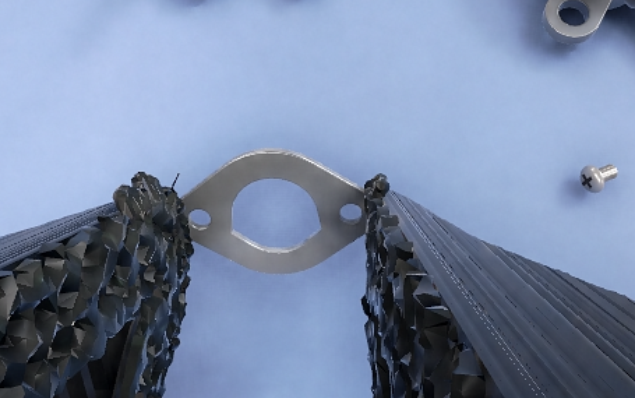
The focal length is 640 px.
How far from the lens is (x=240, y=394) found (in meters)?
0.119

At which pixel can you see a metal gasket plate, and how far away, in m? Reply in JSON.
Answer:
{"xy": [214, 238], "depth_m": 0.098}

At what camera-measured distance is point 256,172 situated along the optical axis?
9.2 cm

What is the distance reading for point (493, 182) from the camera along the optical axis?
0.412ft

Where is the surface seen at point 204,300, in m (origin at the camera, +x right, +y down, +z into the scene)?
(-0.022, 0.020, 0.125)

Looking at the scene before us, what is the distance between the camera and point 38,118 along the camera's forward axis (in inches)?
5.49

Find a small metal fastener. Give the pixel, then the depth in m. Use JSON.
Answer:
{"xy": [589, 173], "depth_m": 0.119}

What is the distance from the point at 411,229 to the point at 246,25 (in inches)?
3.57

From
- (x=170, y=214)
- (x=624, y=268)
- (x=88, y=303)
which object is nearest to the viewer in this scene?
(x=88, y=303)

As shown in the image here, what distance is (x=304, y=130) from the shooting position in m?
0.133

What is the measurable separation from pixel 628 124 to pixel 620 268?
0.029m

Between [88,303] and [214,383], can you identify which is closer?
[88,303]

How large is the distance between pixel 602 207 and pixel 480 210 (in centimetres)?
2.3

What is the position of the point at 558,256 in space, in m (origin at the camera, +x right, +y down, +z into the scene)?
(0.046, 0.011, 0.120)

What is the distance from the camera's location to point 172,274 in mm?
91

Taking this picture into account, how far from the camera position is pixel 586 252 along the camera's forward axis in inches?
4.73

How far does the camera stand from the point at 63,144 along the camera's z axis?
13.7 cm

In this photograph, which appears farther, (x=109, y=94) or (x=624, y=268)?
(x=109, y=94)
